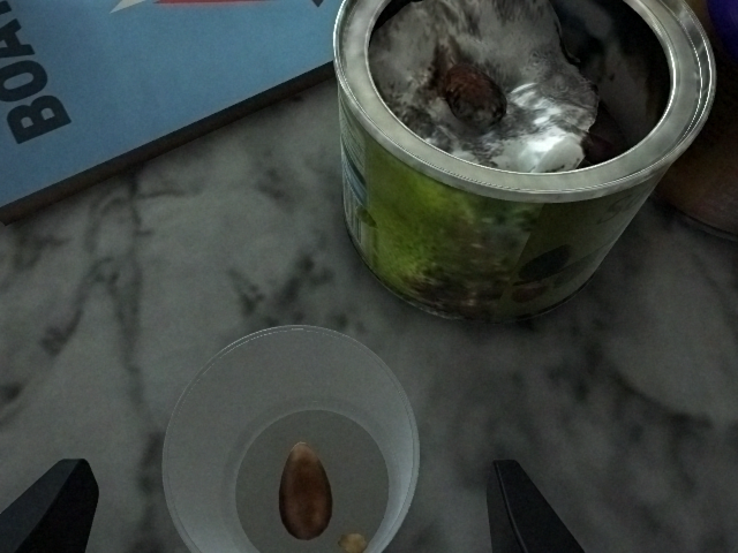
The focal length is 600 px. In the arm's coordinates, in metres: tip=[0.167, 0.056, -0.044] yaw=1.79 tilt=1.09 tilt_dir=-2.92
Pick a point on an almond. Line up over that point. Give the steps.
Almond: pixel (306, 507)
Spot straight below the gripper: (309, 503)
Offset right in the picture ≈ 0.000 m
Offset up in the picture ≈ -0.001 m
Picture right, in the arm's axes = (cos(yaw), sin(yaw)) = (cos(1.79), sin(1.79)) = (-0.217, 0.976)
Picture up, in the arm's axes = (-sin(yaw), cos(yaw)) = (-0.976, -0.217)
Move = offset right × picture right + offset up × picture up = 0.000 × (-0.217, 0.976) + (-0.001) × (-0.976, -0.217) = (0.001, 0.000) m
Target = tip + move = (0.167, 0.056) + (0.001, 0.000) = (0.168, 0.056) m
Length of the move = √(0.001² + 0.000²) = 0.001 m
Lined up to begin with (within 0.02 m)? 0.001 < 0.02, so yes
